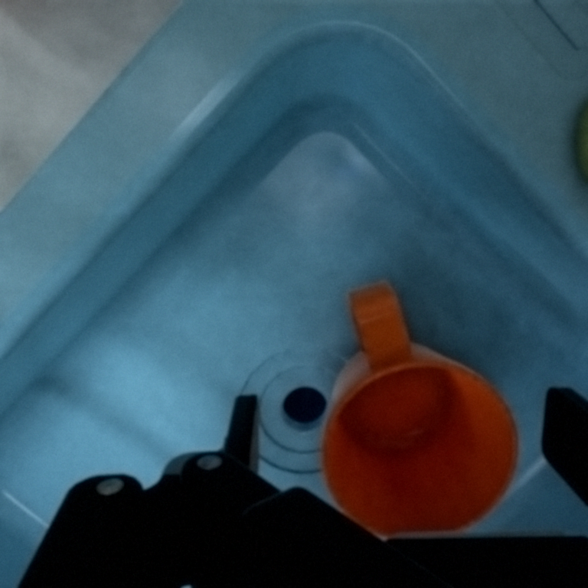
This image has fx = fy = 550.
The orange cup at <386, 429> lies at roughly 20 cm from the camera.
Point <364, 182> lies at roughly 18 cm from the camera.
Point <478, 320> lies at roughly 19 cm from the camera.
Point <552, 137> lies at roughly 13 cm from the camera.
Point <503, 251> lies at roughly 18 cm from the camera.
